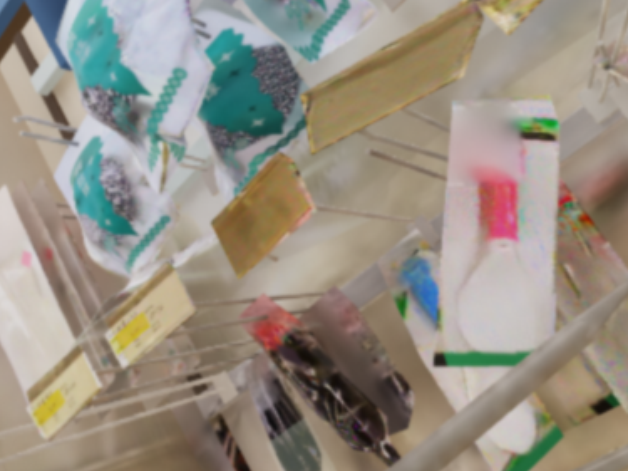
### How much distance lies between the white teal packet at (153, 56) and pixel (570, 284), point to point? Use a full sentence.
Measured point to point, the white teal packet at (153, 56) and pixel (570, 284) are 35.7 centimeters apart.

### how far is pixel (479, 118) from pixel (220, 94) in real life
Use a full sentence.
The segment joining pixel (220, 94) and pixel (479, 118) has a length of 25.8 centimeters.

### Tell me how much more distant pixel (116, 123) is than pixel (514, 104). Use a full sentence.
Depth-wise, pixel (116, 123) exceeds pixel (514, 104) by 7.4 centimeters.

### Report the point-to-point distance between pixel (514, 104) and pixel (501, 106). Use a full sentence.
distance from pixel (514, 104) to pixel (501, 106) is roughly 1.0 centimeters

